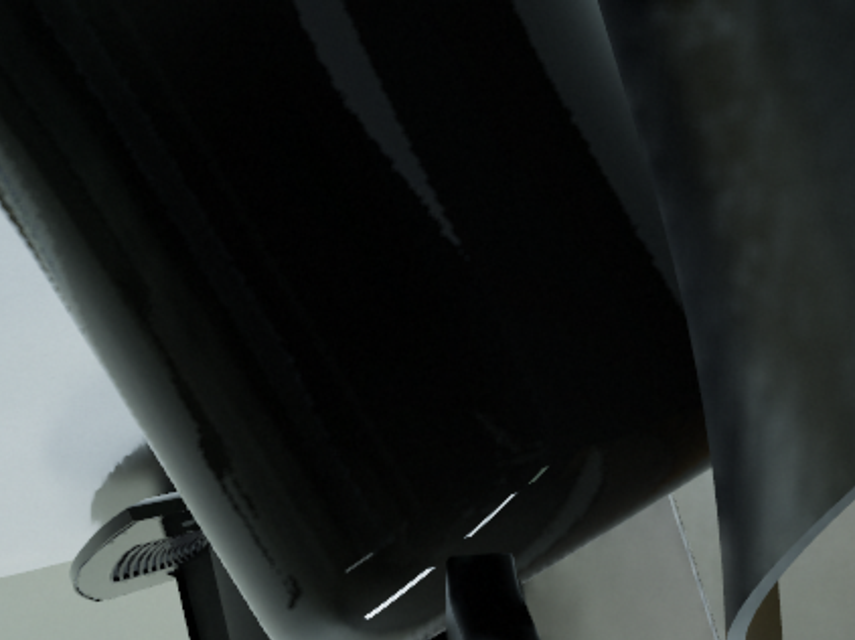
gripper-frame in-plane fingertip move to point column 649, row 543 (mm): right by 58; down by 125
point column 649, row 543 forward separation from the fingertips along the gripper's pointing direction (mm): 352
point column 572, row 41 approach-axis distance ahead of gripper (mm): 140
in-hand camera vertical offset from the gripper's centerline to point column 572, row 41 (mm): up by 57
